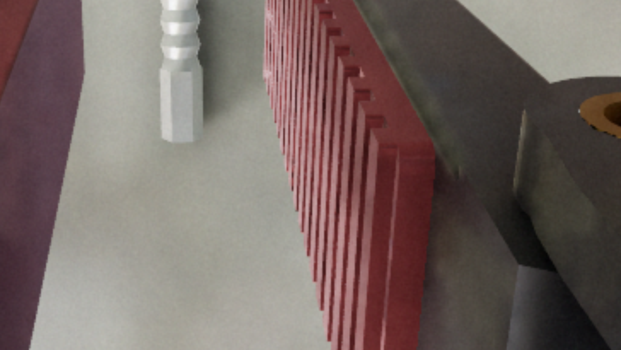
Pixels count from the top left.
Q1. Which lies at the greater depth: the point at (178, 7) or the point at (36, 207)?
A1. point at (178, 7)

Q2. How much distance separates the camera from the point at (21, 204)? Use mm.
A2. 71

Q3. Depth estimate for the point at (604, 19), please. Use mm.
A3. 158

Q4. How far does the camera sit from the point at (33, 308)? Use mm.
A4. 77

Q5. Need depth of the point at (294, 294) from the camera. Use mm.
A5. 165

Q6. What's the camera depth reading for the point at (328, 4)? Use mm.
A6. 82

